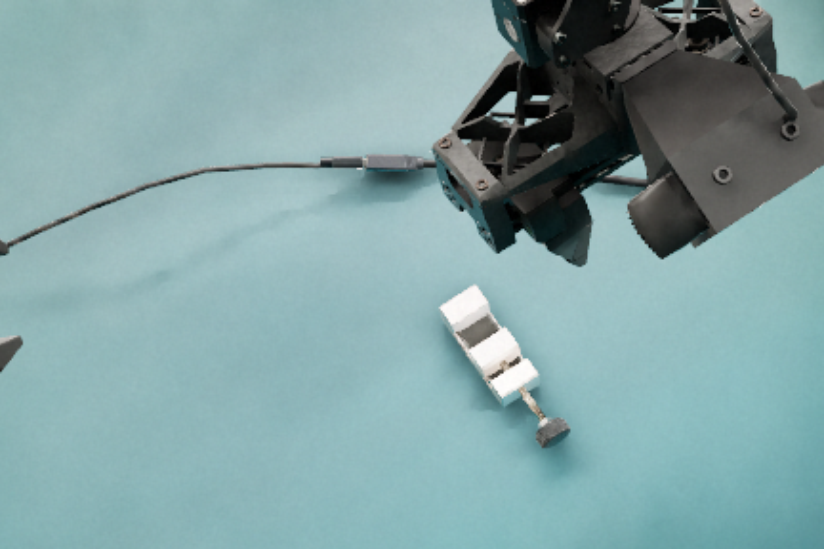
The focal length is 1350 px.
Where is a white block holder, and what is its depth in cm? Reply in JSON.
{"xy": [514, 384], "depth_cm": 74.7}
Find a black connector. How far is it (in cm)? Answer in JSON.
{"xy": [395, 161], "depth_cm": 80.5}
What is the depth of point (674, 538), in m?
0.72
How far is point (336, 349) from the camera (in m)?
0.79
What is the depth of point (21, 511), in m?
0.78
